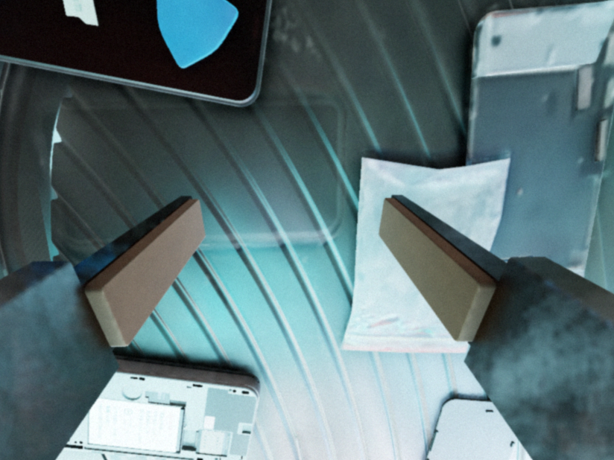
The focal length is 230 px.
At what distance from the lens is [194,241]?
76 mm

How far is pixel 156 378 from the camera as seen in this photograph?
127mm

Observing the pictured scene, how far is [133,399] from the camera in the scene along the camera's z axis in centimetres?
13.0

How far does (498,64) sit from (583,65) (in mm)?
41

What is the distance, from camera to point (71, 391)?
0.037m

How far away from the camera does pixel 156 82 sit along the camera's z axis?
92 millimetres

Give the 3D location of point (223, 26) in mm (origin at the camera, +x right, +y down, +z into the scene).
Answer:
(-34, -82, 87)

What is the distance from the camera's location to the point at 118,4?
0.273ft

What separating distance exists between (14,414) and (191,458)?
163 mm

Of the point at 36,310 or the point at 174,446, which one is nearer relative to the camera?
the point at 36,310

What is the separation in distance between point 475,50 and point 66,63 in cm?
17.4

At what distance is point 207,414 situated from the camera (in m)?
0.136

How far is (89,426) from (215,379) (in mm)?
78

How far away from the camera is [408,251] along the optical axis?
68 millimetres

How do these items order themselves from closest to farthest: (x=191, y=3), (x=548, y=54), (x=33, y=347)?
(x=33, y=347) < (x=191, y=3) < (x=548, y=54)

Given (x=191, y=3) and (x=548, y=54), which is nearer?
(x=191, y=3)

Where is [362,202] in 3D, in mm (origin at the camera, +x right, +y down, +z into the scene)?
(26, -15, 117)

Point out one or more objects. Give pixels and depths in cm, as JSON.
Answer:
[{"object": "black phone", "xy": [9, 23], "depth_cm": 8.1}, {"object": "white battery", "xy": [118, 427], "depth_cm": 13.4}, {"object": "silver open phone", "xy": [220, 421], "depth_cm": 13.8}, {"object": "blue pick", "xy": [197, 5], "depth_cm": 8.4}]
